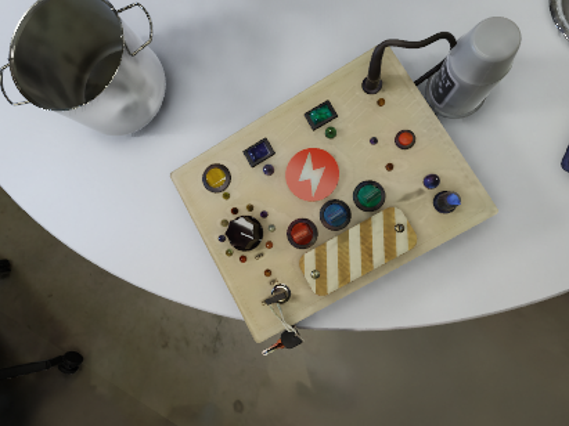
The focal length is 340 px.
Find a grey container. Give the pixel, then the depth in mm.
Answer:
[470, 71], 212 mm

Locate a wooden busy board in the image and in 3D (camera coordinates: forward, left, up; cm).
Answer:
[388, 168], at (24.0, -7.4, 3.2)

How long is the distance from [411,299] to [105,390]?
1155mm

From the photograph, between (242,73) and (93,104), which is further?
(242,73)

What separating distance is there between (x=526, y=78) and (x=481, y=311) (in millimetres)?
184

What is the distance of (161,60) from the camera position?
31.2 centimetres

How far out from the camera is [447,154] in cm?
23.7

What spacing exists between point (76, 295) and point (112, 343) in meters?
0.204

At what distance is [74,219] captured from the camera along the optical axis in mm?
311

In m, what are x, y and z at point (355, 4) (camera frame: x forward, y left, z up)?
(0.289, -0.060, 0.177)

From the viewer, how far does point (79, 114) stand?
0.838 feet

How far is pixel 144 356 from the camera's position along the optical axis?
3.444 ft

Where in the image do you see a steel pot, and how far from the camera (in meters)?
(86, 83), 0.321 meters

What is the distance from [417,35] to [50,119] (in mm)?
341

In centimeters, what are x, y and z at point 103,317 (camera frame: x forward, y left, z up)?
(108.4, 58.9, -34.1)

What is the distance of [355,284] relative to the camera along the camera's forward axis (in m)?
0.238

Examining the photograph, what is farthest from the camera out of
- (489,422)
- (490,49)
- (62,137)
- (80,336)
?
(80,336)

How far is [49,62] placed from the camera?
0.940ft

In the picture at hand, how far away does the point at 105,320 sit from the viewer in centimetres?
108.1

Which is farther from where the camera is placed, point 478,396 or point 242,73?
point 478,396
